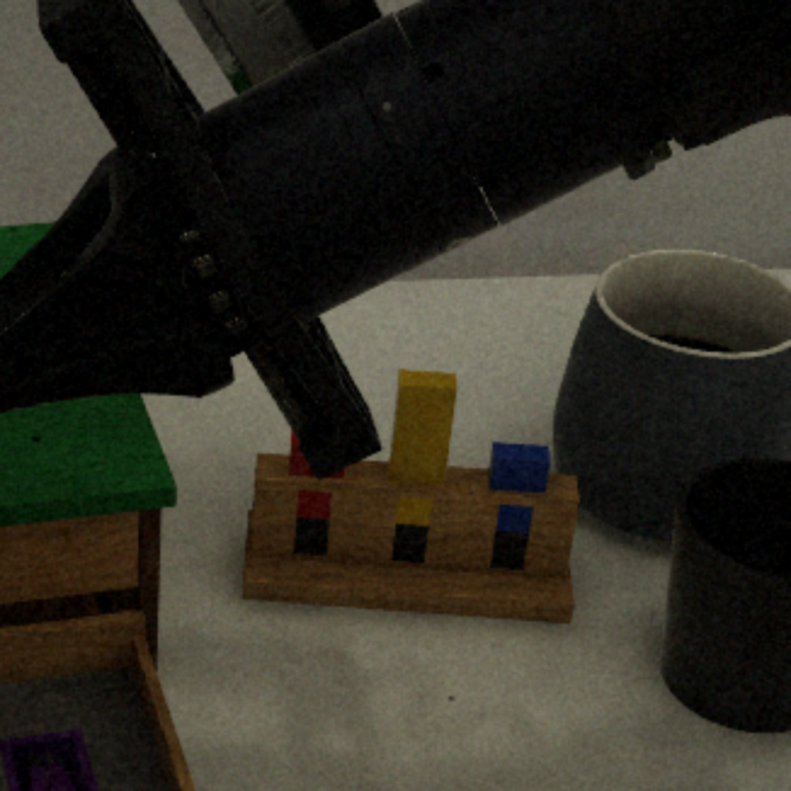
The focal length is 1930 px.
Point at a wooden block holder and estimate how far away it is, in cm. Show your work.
Location: (459, 535)
Edges: (255, 479), (579, 503)
Apparent size = sqrt((579 - 255)**2 + (503 - 479)**2) = 325 px
Physical size ~ 11.6 cm
Depth = focal length * physical size / apparent size = 1930 * 11.6 / 325 = 68.9 cm
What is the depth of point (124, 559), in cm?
59.0
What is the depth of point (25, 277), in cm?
49.1
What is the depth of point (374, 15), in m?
0.471
